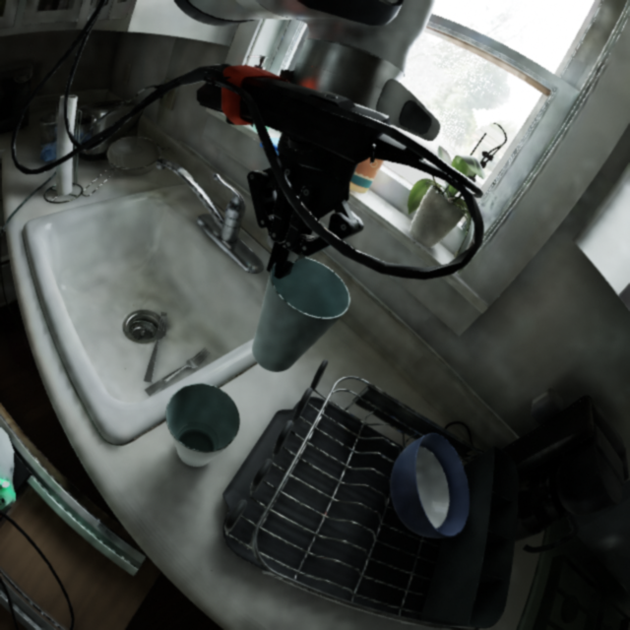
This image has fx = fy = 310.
[INFO] the blue bowl seen at (458, 489) z-depth: 43.4 centimeters
[INFO] the cutlery holder seen at (474, 568) z-depth: 28.8 centimeters
[INFO] the teal cup seen at (295, 311) z-depth: 28.4 centimeters
[INFO] the window sash seen at (537, 143) z-depth: 42.8 centimeters
